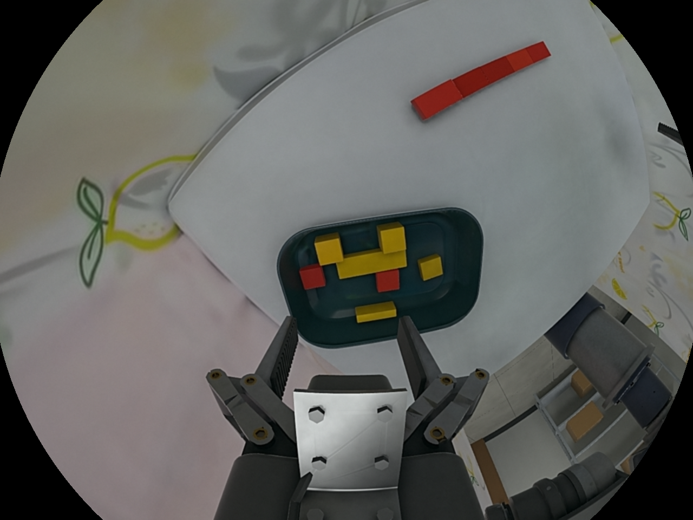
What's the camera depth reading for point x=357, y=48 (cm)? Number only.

21.7

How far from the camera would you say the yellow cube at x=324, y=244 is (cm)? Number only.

28.3

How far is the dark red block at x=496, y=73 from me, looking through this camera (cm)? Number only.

21.5

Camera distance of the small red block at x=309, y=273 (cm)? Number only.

31.1

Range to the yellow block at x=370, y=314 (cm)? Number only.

33.1

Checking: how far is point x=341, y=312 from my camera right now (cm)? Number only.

35.1

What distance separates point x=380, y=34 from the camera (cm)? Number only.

20.9

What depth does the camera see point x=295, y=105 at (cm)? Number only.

24.3

